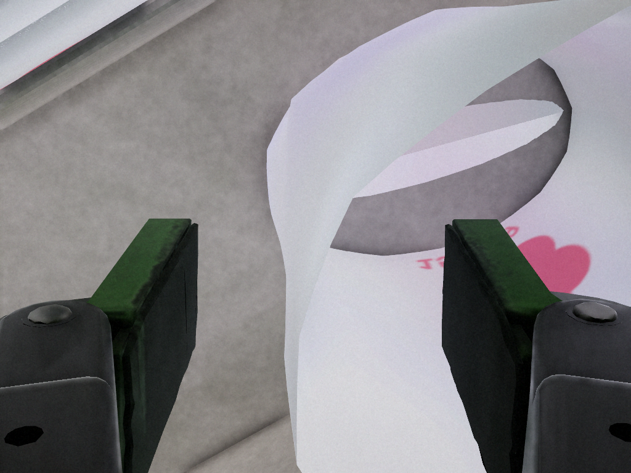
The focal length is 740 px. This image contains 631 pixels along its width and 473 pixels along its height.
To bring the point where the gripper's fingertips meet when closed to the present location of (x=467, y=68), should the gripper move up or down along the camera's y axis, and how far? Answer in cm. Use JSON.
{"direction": "up", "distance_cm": 2.8}

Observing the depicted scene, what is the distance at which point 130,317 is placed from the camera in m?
0.084

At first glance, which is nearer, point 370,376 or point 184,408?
point 370,376

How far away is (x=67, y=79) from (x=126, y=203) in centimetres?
6.7

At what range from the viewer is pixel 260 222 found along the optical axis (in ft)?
0.779

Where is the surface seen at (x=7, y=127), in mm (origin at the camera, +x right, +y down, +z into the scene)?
(-93, -33, 223)

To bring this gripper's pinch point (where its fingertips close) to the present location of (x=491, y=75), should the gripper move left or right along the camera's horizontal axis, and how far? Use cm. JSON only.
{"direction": "right", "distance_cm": 1.9}

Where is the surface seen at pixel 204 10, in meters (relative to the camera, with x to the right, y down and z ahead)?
(-0.033, -0.066, 0.218)

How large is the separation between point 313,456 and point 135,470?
27 mm

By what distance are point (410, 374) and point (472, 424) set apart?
0.074 meters

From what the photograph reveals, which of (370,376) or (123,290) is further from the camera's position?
(370,376)

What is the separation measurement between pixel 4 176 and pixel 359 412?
5.54 inches

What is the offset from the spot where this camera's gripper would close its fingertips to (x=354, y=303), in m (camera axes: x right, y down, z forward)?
(0.010, 0.011, 0.082)

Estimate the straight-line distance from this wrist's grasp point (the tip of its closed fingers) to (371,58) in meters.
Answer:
0.045

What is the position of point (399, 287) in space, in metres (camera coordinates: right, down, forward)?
(0.025, 0.015, 0.224)

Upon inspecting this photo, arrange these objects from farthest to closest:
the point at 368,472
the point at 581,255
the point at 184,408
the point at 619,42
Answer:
the point at 184,408 > the point at 581,255 > the point at 619,42 > the point at 368,472

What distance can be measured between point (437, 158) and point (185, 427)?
12.5 cm

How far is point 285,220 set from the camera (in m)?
0.141

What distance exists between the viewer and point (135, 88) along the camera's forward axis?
8.76 inches

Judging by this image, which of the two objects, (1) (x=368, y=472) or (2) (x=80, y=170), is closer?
(1) (x=368, y=472)

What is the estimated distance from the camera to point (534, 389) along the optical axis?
0.066 m

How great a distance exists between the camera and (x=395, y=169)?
23.5cm

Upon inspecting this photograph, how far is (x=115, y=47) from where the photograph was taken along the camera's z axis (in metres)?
0.158

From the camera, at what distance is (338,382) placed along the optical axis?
0.157 meters

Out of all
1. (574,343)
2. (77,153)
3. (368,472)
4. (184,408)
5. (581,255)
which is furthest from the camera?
(184,408)

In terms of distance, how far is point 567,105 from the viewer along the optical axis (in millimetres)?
235

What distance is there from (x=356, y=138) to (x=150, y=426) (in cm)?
4.8
